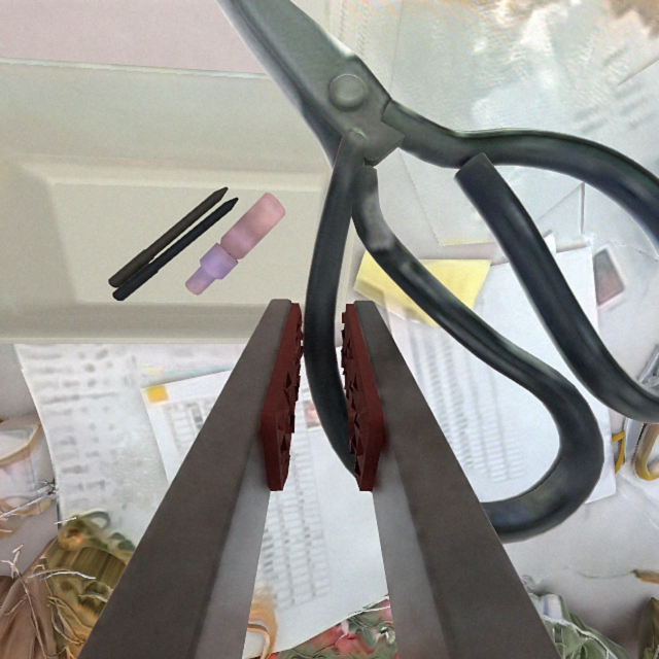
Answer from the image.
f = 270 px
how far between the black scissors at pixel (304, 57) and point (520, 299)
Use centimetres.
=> 29.6 cm
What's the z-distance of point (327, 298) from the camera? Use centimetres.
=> 7.3 cm
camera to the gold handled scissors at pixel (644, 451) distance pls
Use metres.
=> 0.302 m
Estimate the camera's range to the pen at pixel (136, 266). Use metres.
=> 0.248 m
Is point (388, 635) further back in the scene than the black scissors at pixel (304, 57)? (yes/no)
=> Yes
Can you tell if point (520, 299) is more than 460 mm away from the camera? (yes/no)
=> No
